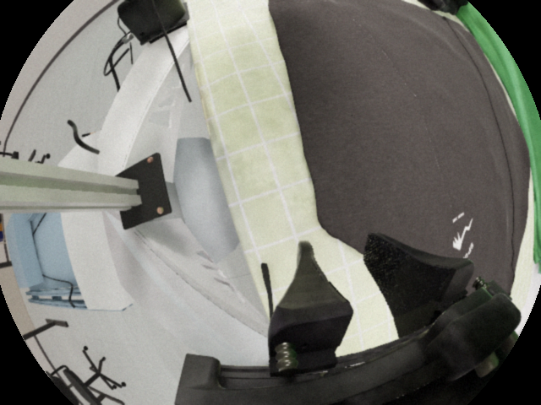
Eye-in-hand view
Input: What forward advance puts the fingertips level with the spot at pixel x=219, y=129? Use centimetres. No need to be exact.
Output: 10 cm
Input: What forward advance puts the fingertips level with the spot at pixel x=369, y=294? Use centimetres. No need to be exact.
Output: 3 cm
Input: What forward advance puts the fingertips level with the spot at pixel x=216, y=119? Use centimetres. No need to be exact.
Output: 11 cm
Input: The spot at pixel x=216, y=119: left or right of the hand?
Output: left
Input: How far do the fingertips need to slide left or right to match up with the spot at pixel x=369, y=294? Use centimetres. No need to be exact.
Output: 7 cm right
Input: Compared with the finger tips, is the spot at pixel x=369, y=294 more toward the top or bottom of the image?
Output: bottom
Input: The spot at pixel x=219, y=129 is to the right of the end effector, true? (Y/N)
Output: N
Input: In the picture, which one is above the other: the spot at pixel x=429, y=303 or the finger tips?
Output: the finger tips
